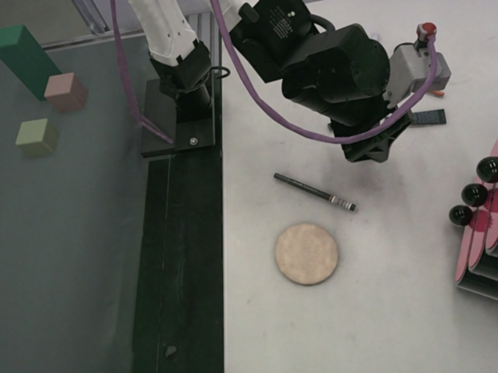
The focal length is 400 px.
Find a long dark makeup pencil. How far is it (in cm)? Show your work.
Pixel: (300, 185)
Endpoints: (274, 174), (355, 208)
Apparent size = sqrt((355 - 274)^2 + (208 - 174)^2) = 88 px
Physical size ≈ 14.3 cm
Depth = focal length * physical size / apparent size = 400 * 14.3 / 88 = 65.0 cm
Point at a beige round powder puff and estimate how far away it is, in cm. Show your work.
Pixel: (315, 258)
Endpoints: (274, 254), (337, 254)
Apparent size = 337 - 274 = 63 px
Physical size ≈ 9.2 cm
Depth = focal length * physical size / apparent size = 400 * 9.2 / 63 = 58.4 cm
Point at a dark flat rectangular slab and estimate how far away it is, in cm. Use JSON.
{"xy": [432, 117], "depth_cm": 66.0}
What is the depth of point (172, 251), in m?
0.632
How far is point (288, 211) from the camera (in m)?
0.633
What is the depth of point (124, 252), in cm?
64.4
